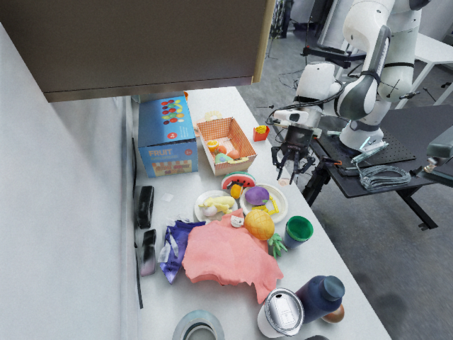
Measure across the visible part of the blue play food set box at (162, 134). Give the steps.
Real span ≈ 20.2 cm
Opposite edges: (138, 137), (194, 131)
Span in the image = √((194 - 138)² + (137 - 131)²) = 56 px
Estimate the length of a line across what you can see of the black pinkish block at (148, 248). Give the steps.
Real span ≈ 12.9 cm
Opposite edges: (147, 275), (149, 230)
Span in the image = √((149 - 147)² + (275 - 230)²) = 45 px
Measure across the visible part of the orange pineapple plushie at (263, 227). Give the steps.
Real span ≈ 7.8 cm
Opposite edges: (256, 237), (271, 218)
Span in the image = √((271 - 256)² + (237 - 218)²) = 24 px
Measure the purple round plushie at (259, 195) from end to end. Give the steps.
Real span ≈ 8.9 cm
Opposite edges: (244, 195), (269, 195)
Span in the image = 269 - 244 = 25 px
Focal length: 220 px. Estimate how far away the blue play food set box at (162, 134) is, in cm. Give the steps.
Distance from the camera = focal length · real span / span in the image = 220 · 20.2 / 56 = 79.4 cm
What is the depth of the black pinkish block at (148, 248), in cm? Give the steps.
Distance from the camera = focal length · real span / span in the image = 220 · 12.9 / 45 = 63.1 cm
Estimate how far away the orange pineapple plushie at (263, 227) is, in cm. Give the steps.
Distance from the camera = focal length · real span / span in the image = 220 · 7.8 / 24 = 71.5 cm
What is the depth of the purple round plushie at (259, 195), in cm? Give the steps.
Distance from the camera = focal length · real span / span in the image = 220 · 8.9 / 25 = 78.3 cm
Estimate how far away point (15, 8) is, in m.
0.26
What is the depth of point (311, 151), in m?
2.37
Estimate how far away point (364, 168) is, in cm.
110.2
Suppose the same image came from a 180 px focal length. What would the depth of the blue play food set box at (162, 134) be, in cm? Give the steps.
Distance from the camera = focal length · real span / span in the image = 180 · 20.2 / 56 = 64.9 cm
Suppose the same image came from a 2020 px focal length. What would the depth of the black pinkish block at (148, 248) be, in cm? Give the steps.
Distance from the camera = focal length · real span / span in the image = 2020 · 12.9 / 45 = 579.1 cm
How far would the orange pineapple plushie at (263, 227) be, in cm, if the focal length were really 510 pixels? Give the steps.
Distance from the camera = focal length · real span / span in the image = 510 · 7.8 / 24 = 165.8 cm
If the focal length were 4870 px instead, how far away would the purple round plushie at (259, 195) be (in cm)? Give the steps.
Distance from the camera = focal length · real span / span in the image = 4870 · 8.9 / 25 = 1733.7 cm
